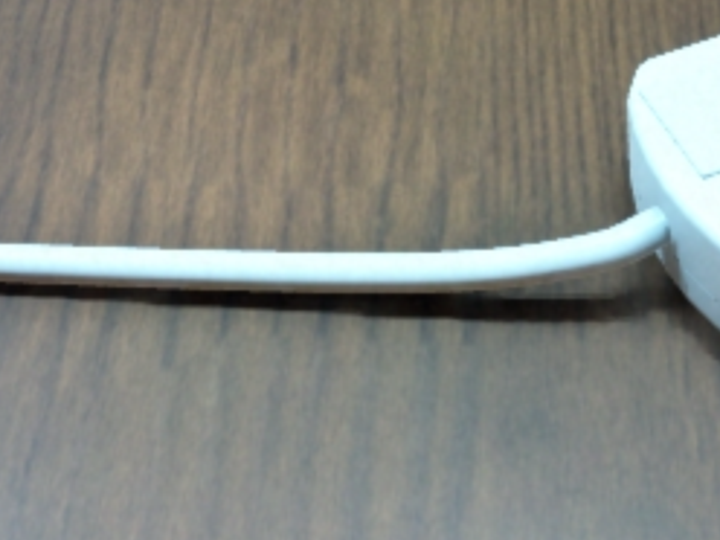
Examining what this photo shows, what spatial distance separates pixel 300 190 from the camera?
33.7 centimetres

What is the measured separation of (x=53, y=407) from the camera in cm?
30.8

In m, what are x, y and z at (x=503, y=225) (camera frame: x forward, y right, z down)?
(0.323, 0.027, -0.008)

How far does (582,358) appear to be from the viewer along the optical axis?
0.978ft

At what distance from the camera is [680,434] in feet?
0.933

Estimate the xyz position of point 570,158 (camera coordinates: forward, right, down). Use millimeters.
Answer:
(332, 40, -21)

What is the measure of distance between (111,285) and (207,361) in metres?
0.026

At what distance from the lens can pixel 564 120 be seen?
1.115 ft

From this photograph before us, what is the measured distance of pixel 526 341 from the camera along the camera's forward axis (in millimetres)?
303

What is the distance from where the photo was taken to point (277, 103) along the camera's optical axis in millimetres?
355

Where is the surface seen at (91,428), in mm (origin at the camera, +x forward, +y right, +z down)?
(303, -46, 27)

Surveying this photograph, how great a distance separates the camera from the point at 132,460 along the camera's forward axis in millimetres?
297

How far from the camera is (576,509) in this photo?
0.277 meters
